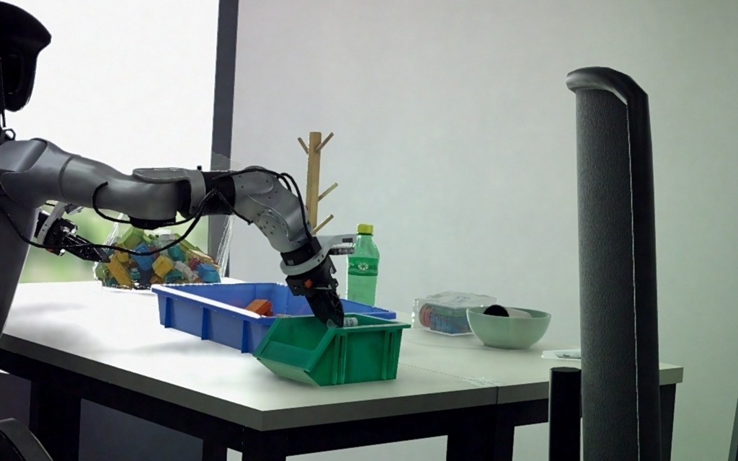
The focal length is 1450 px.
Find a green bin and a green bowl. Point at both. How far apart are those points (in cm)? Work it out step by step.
Green bin: at (322, 361), depth ≈ 191.3 cm
Green bowl: at (509, 327), depth ≈ 231.4 cm
Offset in the image plane ≈ 28.6 cm
Depth offset = 231.4 − 191.3 = 40.1 cm
Distance = √(offset in the image plane² + depth offset²) = √(28.6² + 40.1²) = 49.3 cm
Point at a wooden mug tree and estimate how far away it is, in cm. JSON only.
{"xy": [313, 186], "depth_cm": 281.5}
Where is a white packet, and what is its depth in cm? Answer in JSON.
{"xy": [571, 352], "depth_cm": 229.8}
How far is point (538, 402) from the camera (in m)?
2.083
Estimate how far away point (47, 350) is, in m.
2.114
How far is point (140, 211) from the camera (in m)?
1.869
